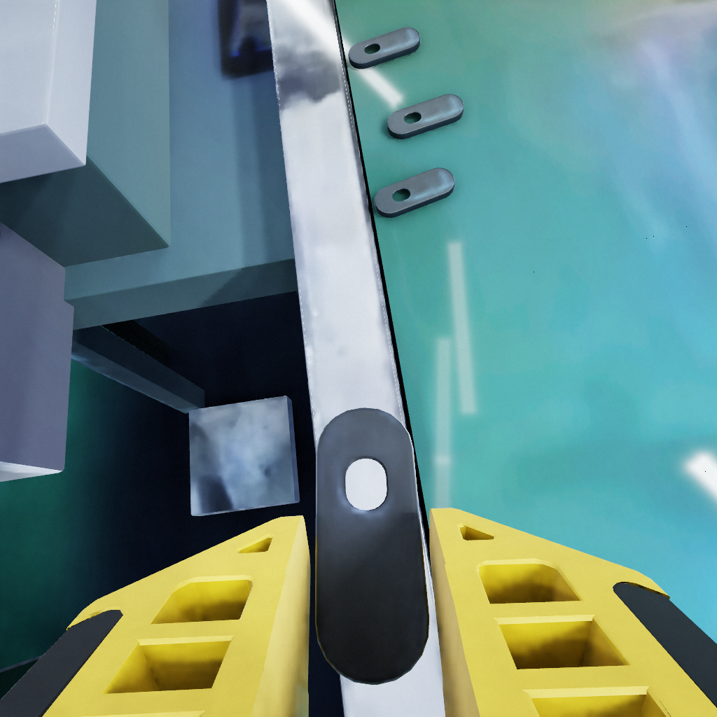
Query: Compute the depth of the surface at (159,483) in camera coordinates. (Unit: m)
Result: About 1.01 meters from the camera.
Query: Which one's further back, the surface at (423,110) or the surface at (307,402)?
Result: The surface at (307,402) is farther.
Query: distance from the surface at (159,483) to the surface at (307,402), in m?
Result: Estimated: 0.33 meters.
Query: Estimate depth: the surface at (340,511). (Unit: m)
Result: Around 0.10 meters.
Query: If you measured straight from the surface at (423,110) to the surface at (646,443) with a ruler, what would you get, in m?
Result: About 0.23 meters.
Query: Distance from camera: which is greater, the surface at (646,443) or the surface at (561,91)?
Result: The surface at (561,91), by depth.
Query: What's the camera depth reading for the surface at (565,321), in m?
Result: Close to 0.27 meters.
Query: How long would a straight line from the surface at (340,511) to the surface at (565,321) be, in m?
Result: Roughly 0.21 meters.
